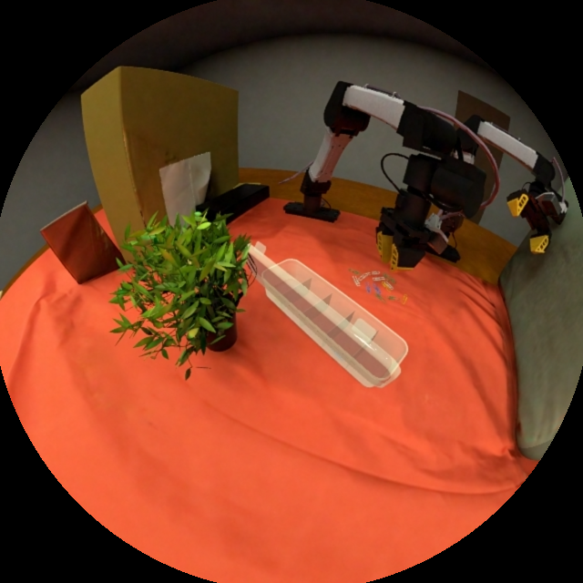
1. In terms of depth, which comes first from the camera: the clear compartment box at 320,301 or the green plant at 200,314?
Between the green plant at 200,314 and the clear compartment box at 320,301, the nearer to the camera turns out to be the green plant.
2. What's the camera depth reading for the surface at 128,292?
Seen from the camera, the surface at 128,292 lies at a depth of 7.7 inches.
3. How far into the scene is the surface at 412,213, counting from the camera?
The camera's distance to the surface at 412,213 comes out to 10.2 inches.
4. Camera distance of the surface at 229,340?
The distance between the lens and the surface at 229,340 is 12.3 inches.
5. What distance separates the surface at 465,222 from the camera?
The surface at 465,222 is at a depth of 34.8 inches.
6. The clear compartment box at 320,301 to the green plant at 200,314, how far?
The real-world distance between the clear compartment box at 320,301 and the green plant at 200,314 is approximately 4.9 inches.
